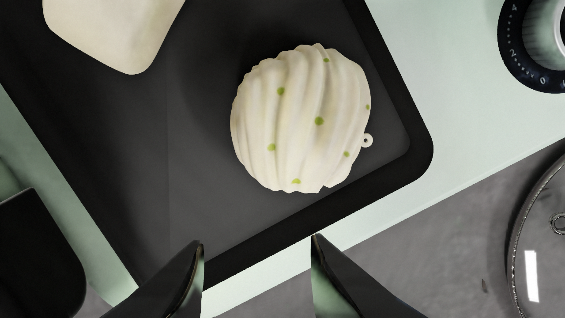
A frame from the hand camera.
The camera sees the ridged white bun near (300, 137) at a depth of 15 centimeters.
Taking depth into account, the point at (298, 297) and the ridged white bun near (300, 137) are 14 centimeters apart.
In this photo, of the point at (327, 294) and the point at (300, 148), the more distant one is the point at (300, 148).
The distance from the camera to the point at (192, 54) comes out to 18 centimeters.
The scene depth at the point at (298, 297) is 26 centimeters.
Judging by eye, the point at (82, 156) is 19 centimeters from the camera.
